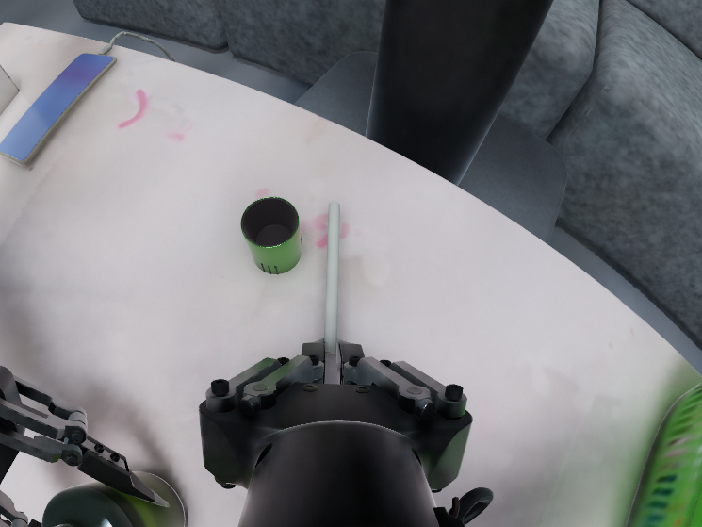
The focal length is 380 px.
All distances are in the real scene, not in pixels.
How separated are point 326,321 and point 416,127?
0.678ft

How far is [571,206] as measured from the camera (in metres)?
0.763

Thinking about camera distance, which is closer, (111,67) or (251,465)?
(251,465)

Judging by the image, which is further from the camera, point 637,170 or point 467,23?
point 637,170

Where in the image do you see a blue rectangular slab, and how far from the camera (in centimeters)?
[80,71], 32.5 centimeters

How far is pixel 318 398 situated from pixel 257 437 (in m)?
0.033

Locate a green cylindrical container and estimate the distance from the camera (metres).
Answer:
(263, 225), 0.250 metres

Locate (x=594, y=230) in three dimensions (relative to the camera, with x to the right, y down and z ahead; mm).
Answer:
(572, -85, 768)

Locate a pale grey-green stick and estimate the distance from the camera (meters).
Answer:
(332, 271), 0.240 meters

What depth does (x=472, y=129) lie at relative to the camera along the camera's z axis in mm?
327

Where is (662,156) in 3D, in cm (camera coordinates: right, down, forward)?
(57.4, -20.2, 51.6)

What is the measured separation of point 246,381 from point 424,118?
0.279 m

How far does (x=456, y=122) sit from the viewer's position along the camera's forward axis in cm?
31.4

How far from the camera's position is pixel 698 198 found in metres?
0.511

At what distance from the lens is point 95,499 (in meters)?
0.123

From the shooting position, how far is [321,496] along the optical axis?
0.199ft

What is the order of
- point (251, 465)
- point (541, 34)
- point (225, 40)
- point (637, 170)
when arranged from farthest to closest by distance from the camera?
1. point (225, 40)
2. point (637, 170)
3. point (541, 34)
4. point (251, 465)

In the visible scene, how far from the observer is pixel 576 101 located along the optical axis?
62.2cm

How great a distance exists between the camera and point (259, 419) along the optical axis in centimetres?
10.8

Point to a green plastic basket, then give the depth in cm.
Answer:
[677,462], 18.0 cm

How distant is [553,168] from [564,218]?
0.853 feet
